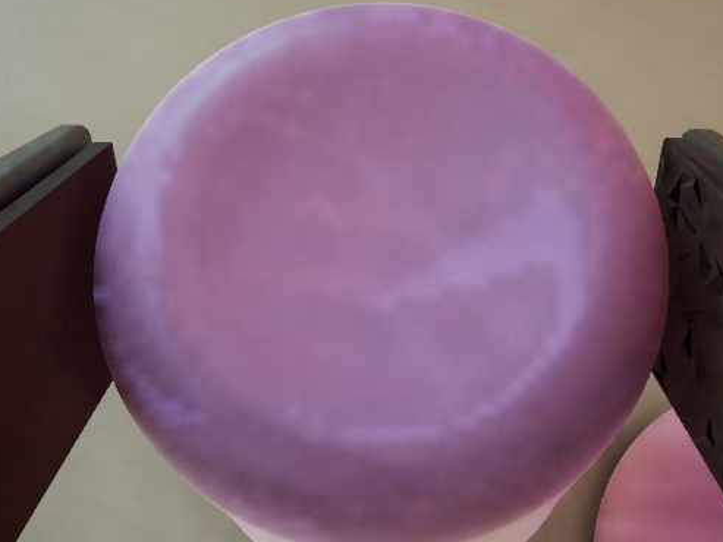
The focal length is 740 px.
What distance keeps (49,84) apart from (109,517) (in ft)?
0.346

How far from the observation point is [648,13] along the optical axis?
18.6cm

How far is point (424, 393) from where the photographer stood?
61mm

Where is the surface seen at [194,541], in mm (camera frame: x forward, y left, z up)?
(148, 33, -54)

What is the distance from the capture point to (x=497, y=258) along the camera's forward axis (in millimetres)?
64

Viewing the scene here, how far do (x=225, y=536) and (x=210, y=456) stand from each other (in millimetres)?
96

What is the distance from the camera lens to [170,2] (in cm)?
19.3

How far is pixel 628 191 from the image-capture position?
0.066 meters

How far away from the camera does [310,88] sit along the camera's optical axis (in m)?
0.070

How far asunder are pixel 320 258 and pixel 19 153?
32 mm

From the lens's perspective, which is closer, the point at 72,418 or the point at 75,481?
the point at 72,418

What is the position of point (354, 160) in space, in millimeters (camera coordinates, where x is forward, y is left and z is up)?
(68, 1, 10)

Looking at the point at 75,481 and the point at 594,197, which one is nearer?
the point at 594,197

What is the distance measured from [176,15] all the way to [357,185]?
14.5cm

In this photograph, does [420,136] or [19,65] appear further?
[19,65]

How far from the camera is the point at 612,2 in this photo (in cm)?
18.8

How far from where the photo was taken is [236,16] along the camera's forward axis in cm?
19.1
